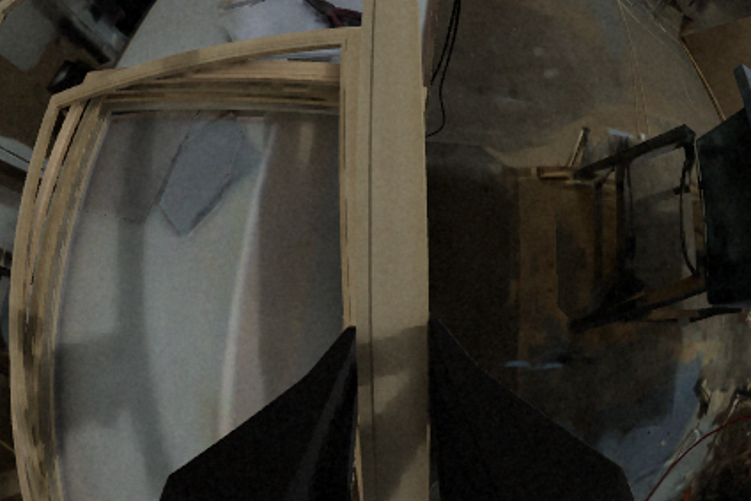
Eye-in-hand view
Cam-frame end effector up/down to face the grey four-sided sheet at 142,137 = up
the bluish-grey hexagonal sheet at 193,161 depth from viewpoint = 34 cm
TCP advance needed to reach the grey four-sided sheet at 142,137 = 28 cm
the bluish-grey hexagonal sheet at 193,161 side relative to gripper (left/right) = left
the grey four-sided sheet at 142,137 L/R of the gripper = left
